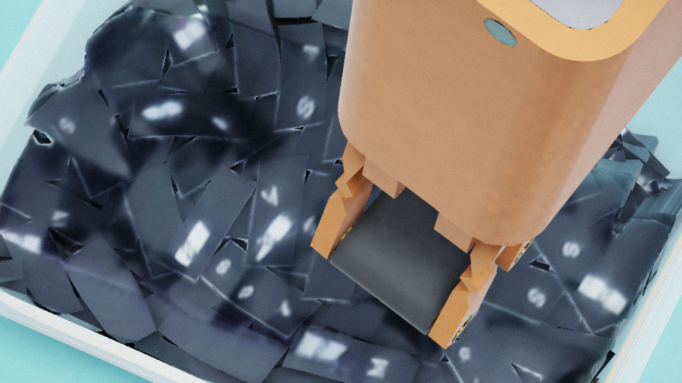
the point at (582, 302) z distance from camera: 52.5 cm
closest between the point at (338, 147) and the point at (428, 40): The point at (428, 40)
the black labels seen at (218, 123) distance from viewpoint: 54.6 cm
range to the point at (659, 231): 52.9 cm
distance camera to the point at (640, 171): 54.3 cm
